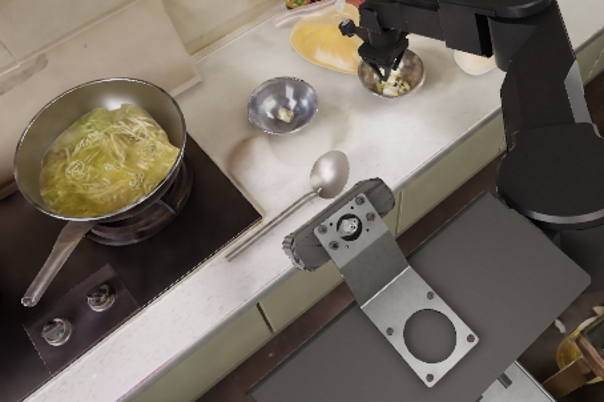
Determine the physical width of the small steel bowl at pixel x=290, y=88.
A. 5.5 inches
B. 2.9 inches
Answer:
A
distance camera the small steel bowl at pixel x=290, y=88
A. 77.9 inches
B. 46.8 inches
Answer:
B
